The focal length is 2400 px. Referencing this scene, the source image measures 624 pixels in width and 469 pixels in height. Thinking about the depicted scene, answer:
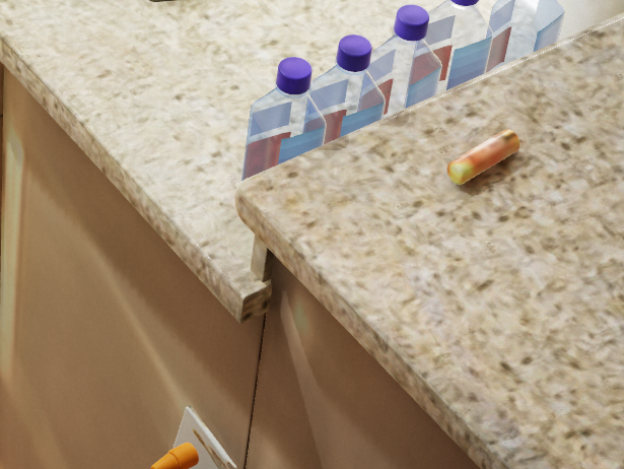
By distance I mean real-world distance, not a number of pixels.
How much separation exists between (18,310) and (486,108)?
726mm

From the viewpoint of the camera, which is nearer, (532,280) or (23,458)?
(532,280)

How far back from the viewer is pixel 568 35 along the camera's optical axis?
7.888ft

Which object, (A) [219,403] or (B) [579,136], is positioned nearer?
(B) [579,136]

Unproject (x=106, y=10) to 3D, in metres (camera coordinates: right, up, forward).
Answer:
(-0.207, 0.225, 2.413)

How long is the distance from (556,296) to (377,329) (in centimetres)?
16.3

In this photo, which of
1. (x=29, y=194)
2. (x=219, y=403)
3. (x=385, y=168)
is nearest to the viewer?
(x=385, y=168)

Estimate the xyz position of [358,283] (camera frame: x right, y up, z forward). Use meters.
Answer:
(0.040, -0.042, 2.031)

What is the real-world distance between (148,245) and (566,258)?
18.63 inches

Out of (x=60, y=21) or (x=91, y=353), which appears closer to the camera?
(x=60, y=21)

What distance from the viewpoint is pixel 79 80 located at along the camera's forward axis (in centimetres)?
233.8

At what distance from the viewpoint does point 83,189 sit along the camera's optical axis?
7.978ft

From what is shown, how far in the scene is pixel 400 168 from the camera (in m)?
2.133

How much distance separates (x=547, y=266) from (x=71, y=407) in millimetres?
790

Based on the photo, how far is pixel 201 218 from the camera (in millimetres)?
2227

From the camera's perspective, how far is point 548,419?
6.396 feet

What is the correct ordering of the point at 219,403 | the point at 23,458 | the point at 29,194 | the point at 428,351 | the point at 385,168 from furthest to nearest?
the point at 23,458 > the point at 29,194 > the point at 219,403 > the point at 385,168 > the point at 428,351

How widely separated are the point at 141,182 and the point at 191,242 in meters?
0.086

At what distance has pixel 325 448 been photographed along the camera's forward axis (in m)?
2.219

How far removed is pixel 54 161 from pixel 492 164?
538 mm

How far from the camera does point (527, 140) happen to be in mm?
2176

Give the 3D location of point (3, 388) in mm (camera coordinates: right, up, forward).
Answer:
(-364, -181, 2828)

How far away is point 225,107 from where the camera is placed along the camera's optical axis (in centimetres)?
233.4
